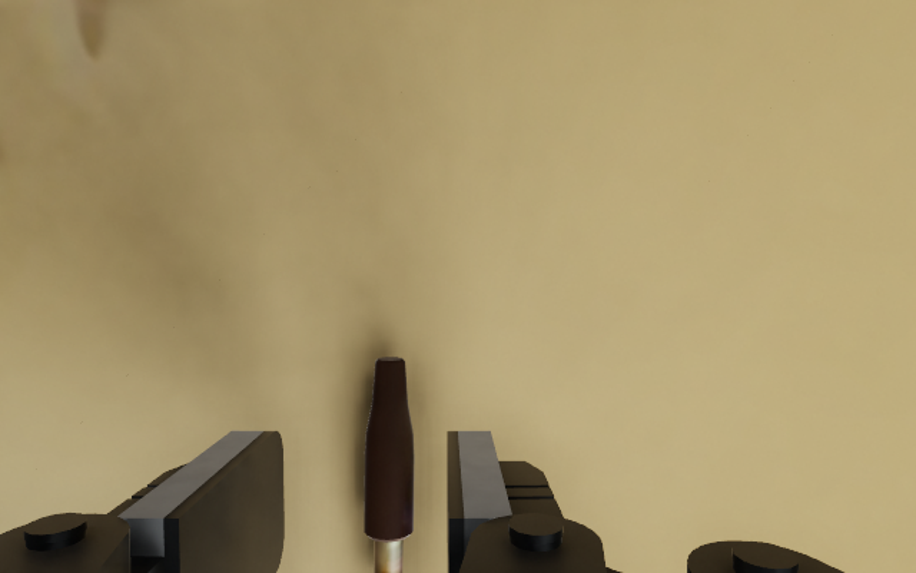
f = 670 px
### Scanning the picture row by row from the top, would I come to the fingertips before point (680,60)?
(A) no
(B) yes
(A) no

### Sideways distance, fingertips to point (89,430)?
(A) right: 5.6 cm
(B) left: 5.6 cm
(B) left: 5.6 cm

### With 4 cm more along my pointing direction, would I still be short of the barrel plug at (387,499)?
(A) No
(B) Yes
(A) No

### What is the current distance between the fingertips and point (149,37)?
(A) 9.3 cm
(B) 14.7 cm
(A) 9.3 cm

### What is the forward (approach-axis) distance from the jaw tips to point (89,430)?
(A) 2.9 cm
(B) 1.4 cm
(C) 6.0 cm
(A) 2.9 cm

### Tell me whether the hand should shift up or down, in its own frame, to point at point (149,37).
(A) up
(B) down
(A) up

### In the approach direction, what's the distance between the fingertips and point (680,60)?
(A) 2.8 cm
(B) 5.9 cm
(A) 2.8 cm

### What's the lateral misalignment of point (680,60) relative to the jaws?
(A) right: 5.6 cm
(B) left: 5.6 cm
(A) right: 5.6 cm

